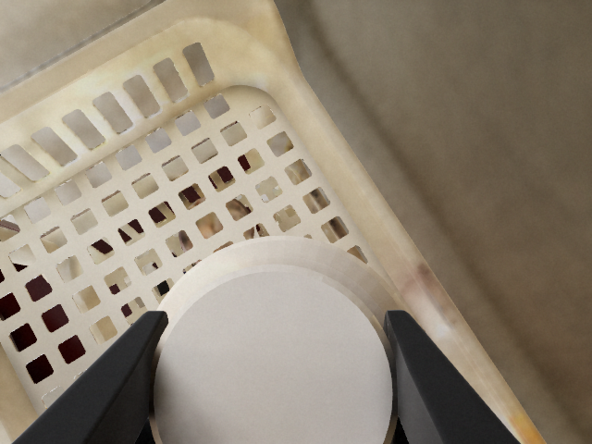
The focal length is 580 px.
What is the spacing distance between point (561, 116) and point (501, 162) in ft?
0.113

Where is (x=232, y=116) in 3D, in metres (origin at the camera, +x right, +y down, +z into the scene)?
(-0.026, -0.044, 0.239)

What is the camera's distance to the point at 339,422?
0.073 meters

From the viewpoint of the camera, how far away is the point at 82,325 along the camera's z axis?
0.735 feet

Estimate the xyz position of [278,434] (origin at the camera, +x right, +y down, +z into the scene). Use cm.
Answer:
(-0.2, 2.7, 7.3)

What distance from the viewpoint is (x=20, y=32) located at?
0.263 metres

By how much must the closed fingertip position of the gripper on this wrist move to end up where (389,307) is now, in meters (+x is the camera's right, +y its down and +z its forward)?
(0.020, -0.002, 0.017)

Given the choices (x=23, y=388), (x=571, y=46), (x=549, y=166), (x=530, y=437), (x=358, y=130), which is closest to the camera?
(x=571, y=46)

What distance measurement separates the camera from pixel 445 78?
0.154 m

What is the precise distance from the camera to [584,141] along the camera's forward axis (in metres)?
0.115

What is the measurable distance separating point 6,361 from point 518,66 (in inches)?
8.08

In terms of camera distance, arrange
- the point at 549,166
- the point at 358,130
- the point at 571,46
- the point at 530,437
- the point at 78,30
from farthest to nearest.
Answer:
1. the point at 78,30
2. the point at 358,130
3. the point at 530,437
4. the point at 549,166
5. the point at 571,46

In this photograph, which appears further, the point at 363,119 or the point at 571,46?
the point at 363,119

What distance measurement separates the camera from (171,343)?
0.075 metres

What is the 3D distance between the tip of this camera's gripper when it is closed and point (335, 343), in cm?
1.6

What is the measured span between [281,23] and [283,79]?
0.023 meters

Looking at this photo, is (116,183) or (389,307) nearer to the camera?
(389,307)

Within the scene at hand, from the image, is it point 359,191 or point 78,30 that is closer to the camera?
point 359,191

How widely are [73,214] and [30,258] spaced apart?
0.085 metres

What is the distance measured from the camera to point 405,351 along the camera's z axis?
72 mm

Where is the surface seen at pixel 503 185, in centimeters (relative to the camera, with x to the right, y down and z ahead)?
(5.7, -1.0, 15.7)

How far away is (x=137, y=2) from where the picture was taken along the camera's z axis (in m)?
0.290

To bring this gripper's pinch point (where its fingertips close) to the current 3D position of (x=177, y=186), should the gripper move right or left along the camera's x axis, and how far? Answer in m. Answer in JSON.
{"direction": "left", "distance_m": 0.045}

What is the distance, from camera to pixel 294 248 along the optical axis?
0.109 m

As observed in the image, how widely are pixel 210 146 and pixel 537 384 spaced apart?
0.707 ft

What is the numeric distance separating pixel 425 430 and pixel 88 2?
0.268 meters

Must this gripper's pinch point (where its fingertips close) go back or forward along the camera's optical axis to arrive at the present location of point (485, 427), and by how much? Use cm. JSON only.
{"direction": "back", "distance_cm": 3.3}
